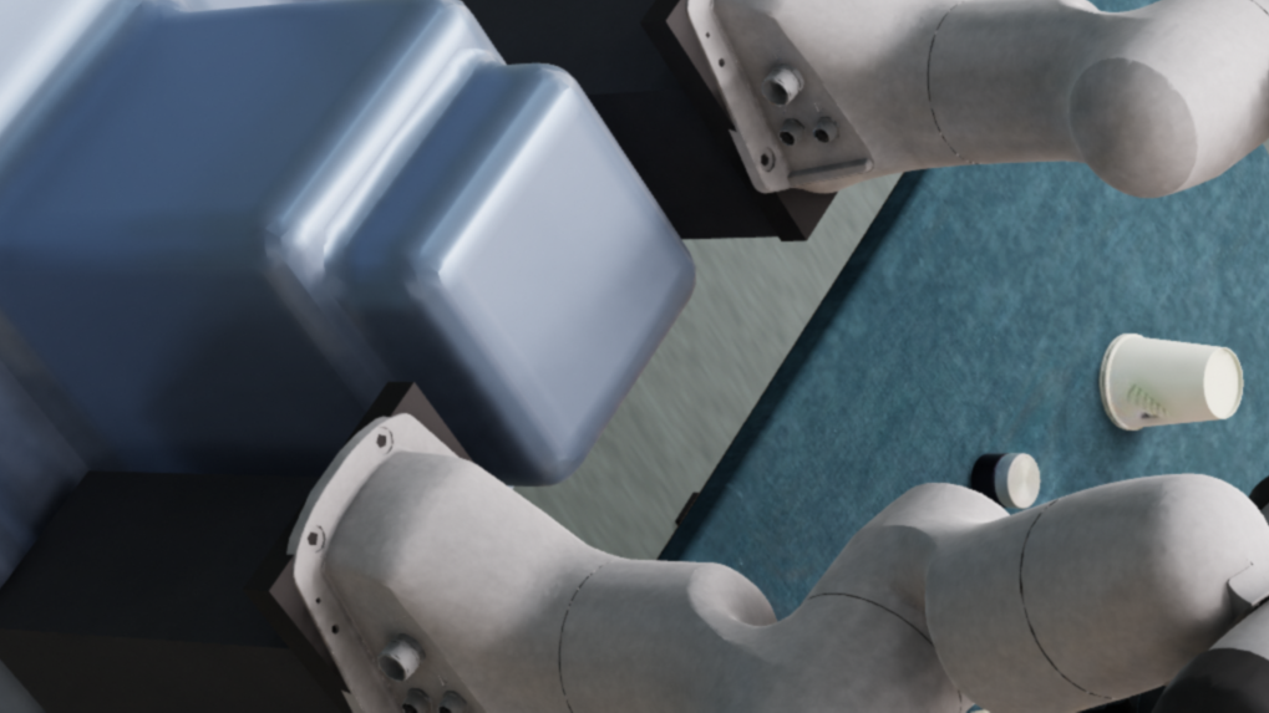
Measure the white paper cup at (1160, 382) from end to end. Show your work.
Physical size ≈ 10.5 cm
Edges: (1104, 382), (1242, 382)
Apparent size = 1242 - 1104 = 138 px
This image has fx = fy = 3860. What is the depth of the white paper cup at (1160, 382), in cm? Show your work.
Depth = focal length · physical size / apparent size = 3860 · 10.5 / 138 = 293.7 cm
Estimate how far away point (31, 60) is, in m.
2.61
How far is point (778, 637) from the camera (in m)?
2.13
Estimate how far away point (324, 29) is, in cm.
251.9
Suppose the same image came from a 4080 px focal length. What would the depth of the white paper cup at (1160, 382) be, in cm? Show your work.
Depth = focal length · physical size / apparent size = 4080 · 10.5 / 138 = 310.4 cm
